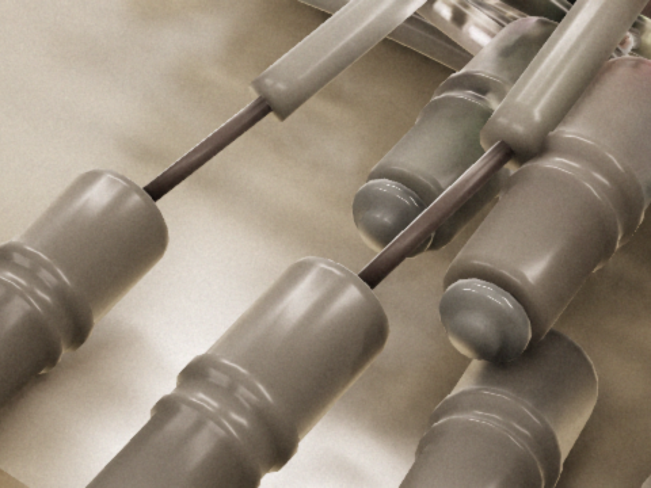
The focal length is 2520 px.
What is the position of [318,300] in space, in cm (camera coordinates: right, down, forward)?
(-0.1, 0.9, 42.0)

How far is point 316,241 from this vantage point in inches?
19.43

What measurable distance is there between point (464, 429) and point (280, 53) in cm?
17.3

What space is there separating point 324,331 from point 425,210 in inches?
1.22

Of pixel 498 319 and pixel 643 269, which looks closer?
pixel 498 319

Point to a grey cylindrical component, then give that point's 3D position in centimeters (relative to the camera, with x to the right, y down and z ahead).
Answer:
(602, 130), at (4.8, -1.9, 43.3)

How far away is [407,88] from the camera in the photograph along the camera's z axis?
1.782 ft

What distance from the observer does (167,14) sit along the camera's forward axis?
1.889 feet

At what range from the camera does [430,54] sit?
532 millimetres

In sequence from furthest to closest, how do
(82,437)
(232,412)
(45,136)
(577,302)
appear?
(45,136), (577,302), (82,437), (232,412)

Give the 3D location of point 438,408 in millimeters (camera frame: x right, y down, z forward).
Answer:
(19, 27, 414)

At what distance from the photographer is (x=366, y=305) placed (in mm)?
423

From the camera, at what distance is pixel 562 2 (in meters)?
0.52

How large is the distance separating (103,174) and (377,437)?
0.07 m

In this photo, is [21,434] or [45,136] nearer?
[21,434]

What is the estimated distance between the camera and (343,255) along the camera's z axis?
0.49m

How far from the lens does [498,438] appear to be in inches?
15.86

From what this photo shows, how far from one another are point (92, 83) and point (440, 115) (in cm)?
11.6
